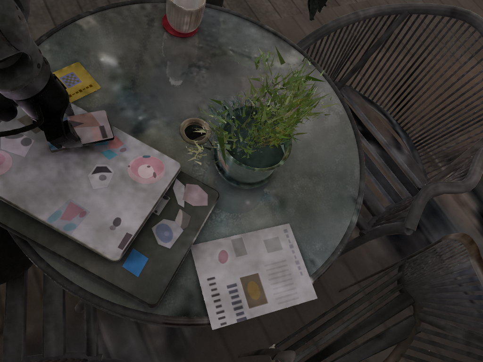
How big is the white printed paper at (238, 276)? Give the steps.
Actual size ~ 20.5 cm
Edges: (200, 288), (302, 257)
Size in pixels = sqrt((302 - 200)**2 + (288 - 257)**2) = 107 px
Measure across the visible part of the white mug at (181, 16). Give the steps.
Actual size ~ 8.4 cm
Edges: (166, 16), (202, 16)
Size in pixels = 202 - 166 = 36 px
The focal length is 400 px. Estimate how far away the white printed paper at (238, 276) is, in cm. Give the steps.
Distance = focal length * actual size / size in pixels = 400 * 20.5 / 107 = 76.6 cm
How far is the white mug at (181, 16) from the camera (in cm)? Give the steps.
Distance = focal length * actual size / size in pixels = 400 * 8.4 / 36 = 93.3 cm
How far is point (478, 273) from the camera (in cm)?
87.8
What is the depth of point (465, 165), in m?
1.141
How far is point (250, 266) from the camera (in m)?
0.747
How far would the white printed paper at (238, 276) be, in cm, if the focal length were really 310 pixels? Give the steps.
Distance = focal length * actual size / size in pixels = 310 * 20.5 / 107 = 59.4 cm
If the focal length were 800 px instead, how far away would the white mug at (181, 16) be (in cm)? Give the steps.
Distance = focal length * actual size / size in pixels = 800 * 8.4 / 36 = 186.7 cm
